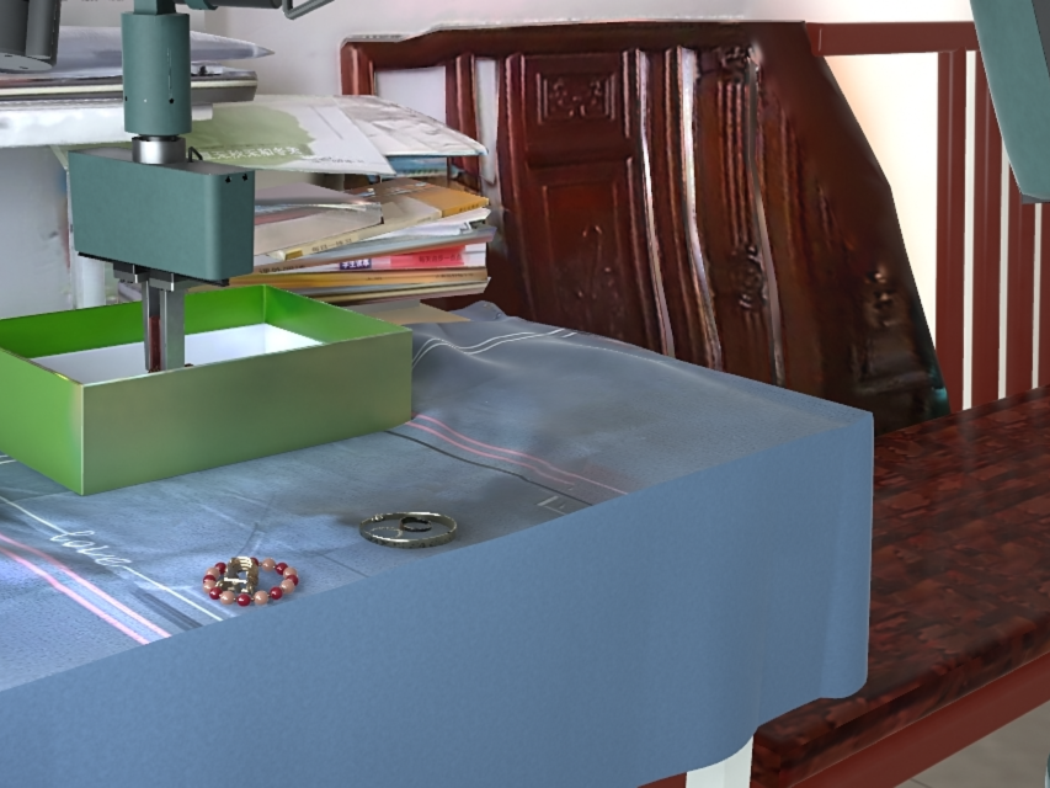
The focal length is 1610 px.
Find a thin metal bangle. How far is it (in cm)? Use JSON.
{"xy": [376, 538], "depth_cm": 99.1}
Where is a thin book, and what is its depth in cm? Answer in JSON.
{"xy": [266, 265], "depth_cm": 139.0}
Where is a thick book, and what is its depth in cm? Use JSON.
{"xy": [292, 219], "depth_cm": 139.7}
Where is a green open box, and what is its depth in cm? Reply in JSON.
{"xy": [261, 400], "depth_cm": 114.8}
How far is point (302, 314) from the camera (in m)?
1.332
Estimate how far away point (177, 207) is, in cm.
111.1
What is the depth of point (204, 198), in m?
1.093
